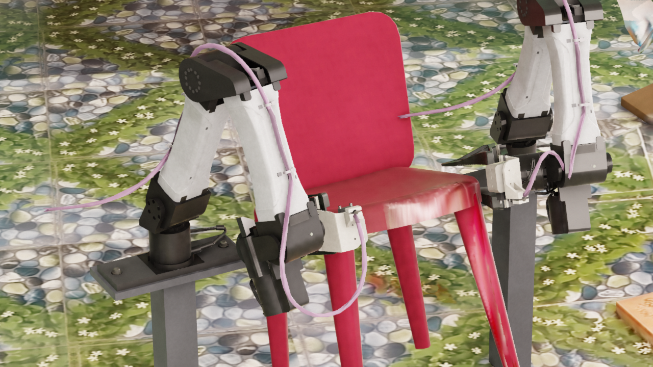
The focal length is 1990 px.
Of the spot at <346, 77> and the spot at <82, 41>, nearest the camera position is the spot at <346, 77>.
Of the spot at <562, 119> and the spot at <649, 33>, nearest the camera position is the spot at <562, 119>.
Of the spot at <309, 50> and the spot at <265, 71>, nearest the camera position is the spot at <265, 71>.
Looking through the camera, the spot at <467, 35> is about 484 cm away.
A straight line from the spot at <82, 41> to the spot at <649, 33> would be 164 cm long.
